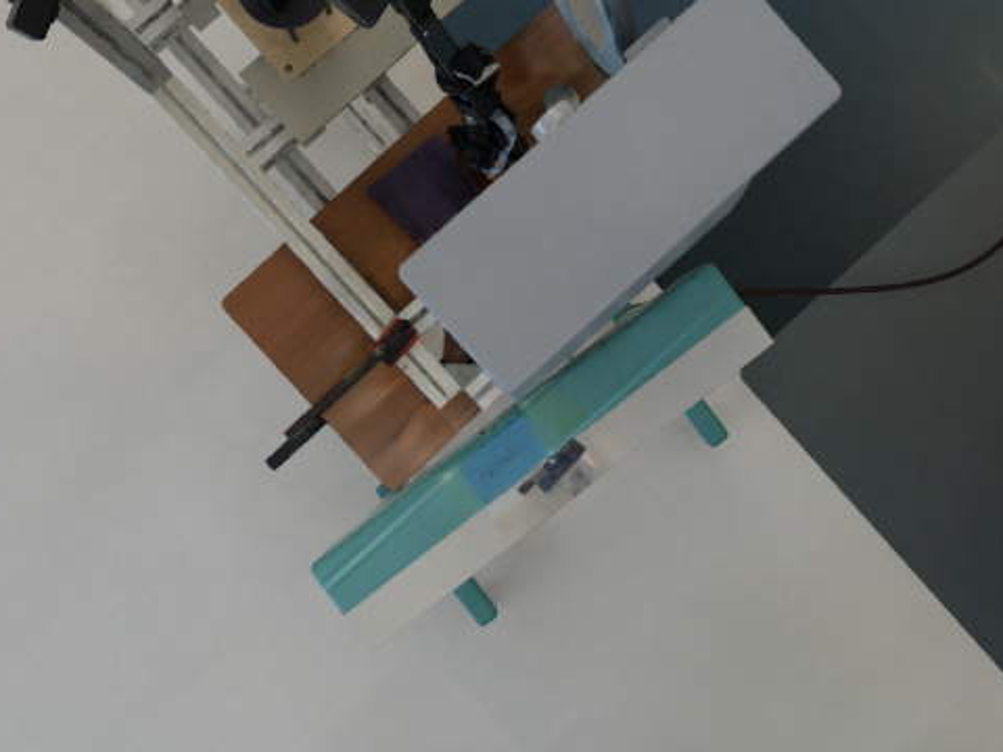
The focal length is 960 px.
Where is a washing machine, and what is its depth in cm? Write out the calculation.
Pixel: (567, 216)
Edges: (454, 338), (792, 33)
Span in pixels = √((792 - 454)² + (338 - 33)²) = 455 px
Actual span ≈ 36.4 cm
Depth = focal length · actual span / span in pixels = 960 · 36.4 / 455 = 76.8 cm
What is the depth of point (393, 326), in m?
1.17
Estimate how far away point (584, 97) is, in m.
1.23
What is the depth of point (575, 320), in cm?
75.7
